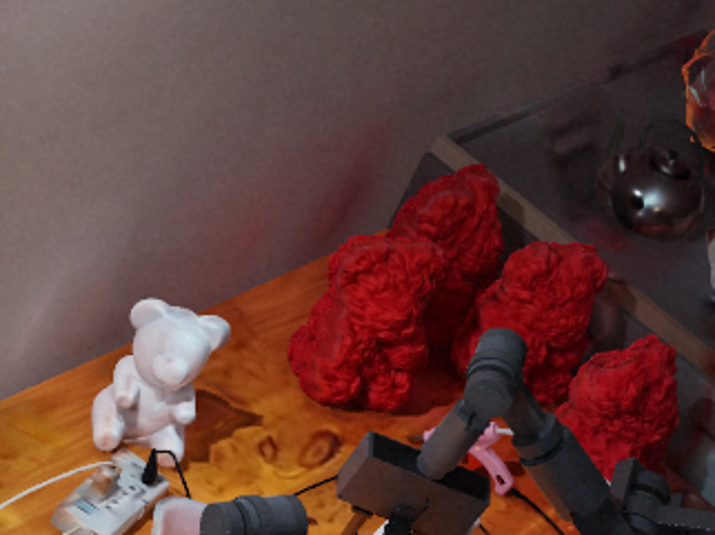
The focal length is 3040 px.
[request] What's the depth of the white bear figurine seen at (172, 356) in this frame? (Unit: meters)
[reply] 3.79
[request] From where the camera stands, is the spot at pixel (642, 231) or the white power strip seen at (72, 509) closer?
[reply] white power strip seen at (72, 509)
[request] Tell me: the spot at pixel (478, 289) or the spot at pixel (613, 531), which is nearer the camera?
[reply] spot at pixel (613, 531)
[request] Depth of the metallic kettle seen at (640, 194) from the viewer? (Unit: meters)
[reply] 4.51
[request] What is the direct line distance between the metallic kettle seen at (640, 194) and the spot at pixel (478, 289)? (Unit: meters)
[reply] 0.34
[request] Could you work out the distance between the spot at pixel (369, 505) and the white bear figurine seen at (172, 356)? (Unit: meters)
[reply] 0.34
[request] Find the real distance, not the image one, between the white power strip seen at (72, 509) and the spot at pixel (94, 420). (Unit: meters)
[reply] 0.18
